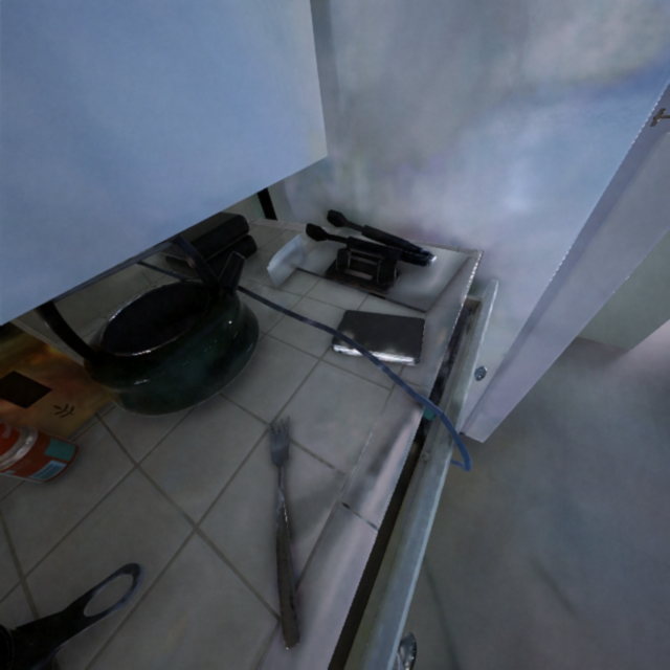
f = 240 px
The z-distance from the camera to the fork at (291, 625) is 178 millimetres.
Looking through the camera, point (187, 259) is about 305 millimetres away.
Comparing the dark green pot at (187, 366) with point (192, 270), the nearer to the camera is the dark green pot at (187, 366).
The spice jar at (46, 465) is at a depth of 266 millimetres.
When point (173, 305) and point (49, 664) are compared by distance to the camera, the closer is point (49, 664).
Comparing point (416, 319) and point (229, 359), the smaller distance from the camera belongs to point (229, 359).
